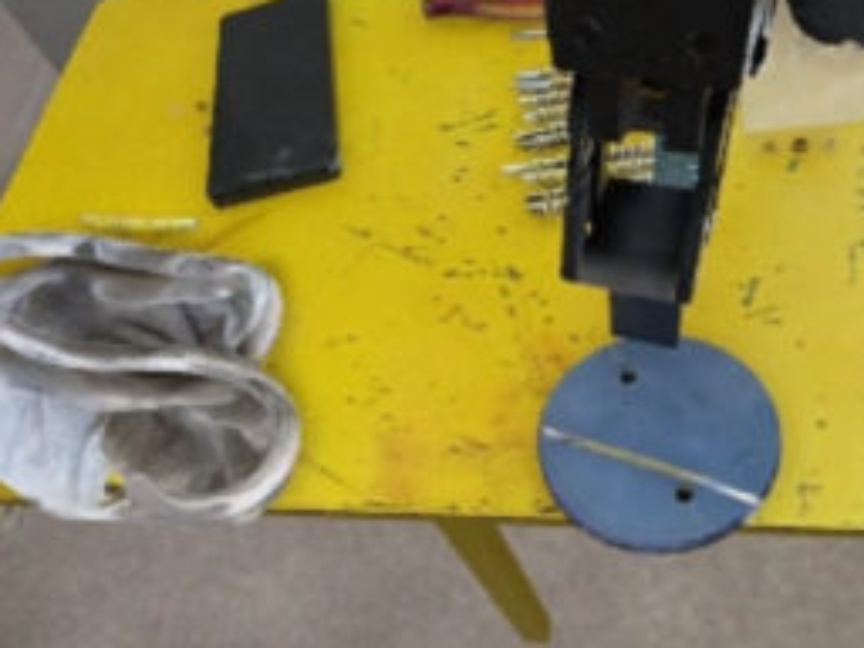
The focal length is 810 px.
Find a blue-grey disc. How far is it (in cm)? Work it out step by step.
Location: (632, 507)
Endpoints: (536, 442), (778, 442)
Span in pixels = 778 − 536 = 242 px
Real span ≈ 8.7 cm
Distance from the camera = focal length × real span ÷ span in pixels = 810 × 8.7 ÷ 242 = 29.1 cm
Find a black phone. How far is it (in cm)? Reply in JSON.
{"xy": [285, 79], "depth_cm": 43.7}
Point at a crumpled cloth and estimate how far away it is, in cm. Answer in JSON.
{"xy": [102, 430], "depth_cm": 35.1}
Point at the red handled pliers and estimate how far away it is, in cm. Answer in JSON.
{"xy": [518, 1], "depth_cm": 41.7}
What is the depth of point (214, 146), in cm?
42.4
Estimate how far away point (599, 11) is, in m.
0.16
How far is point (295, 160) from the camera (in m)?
0.41
